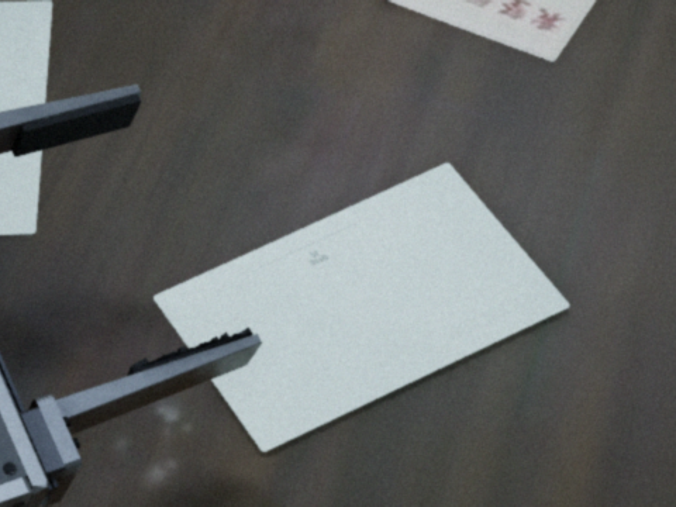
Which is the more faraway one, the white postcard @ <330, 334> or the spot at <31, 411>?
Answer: the white postcard @ <330, 334>
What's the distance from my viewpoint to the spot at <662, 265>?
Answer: 88.5 centimeters
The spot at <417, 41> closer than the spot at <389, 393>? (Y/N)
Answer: N
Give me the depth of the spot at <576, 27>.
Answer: 97.6 centimeters
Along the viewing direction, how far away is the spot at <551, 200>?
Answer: 90.8 centimeters
